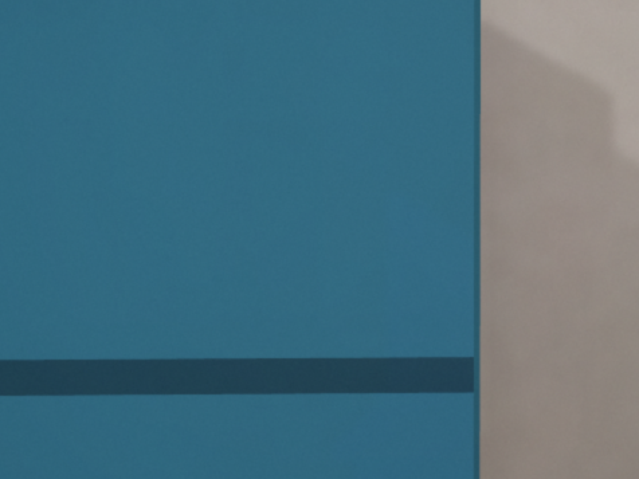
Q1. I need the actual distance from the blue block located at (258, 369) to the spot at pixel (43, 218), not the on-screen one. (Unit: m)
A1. 0.014 meters

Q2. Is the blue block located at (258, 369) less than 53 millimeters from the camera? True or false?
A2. false

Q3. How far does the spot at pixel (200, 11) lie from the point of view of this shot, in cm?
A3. 8.1 centimeters

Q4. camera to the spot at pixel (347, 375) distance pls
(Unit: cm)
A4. 8.3 centimeters

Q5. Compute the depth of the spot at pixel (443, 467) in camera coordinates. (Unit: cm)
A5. 8.3 centimeters

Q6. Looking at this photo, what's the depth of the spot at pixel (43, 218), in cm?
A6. 8.2 centimeters

